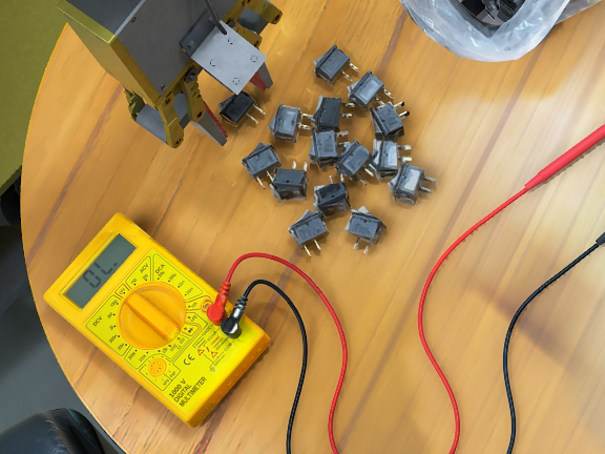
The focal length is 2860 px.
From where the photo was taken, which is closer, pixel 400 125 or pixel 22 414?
pixel 400 125

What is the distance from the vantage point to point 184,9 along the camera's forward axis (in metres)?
1.553

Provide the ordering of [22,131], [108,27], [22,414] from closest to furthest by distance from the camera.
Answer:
[108,27]
[22,131]
[22,414]

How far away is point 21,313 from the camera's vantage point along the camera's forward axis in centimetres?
233.9

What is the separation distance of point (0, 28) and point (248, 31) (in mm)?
497

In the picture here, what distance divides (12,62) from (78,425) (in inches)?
17.56

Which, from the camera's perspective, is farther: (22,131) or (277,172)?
(22,131)

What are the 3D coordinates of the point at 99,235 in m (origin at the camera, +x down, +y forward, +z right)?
(0.005, 1.702, -0.121)

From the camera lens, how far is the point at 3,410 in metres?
2.315

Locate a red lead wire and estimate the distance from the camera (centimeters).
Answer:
(420, 317), 166.1 centimeters

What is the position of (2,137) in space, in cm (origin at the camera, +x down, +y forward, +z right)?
(-6.5, 206.8, -21.6)

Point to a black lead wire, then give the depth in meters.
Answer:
(506, 342), 1.645 meters

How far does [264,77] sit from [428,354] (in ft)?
0.639

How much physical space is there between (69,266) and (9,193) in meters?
0.534

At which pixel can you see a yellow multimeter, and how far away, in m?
(172,320), 1.676 m

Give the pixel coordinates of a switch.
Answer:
(240, 104)

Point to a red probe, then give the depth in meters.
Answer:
(582, 148), 1.668 meters

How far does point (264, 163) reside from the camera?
1.704 m

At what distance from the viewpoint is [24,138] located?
2064mm

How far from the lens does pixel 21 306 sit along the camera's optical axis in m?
2.341

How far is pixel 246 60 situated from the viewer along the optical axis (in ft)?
5.209

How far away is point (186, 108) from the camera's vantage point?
5.404ft
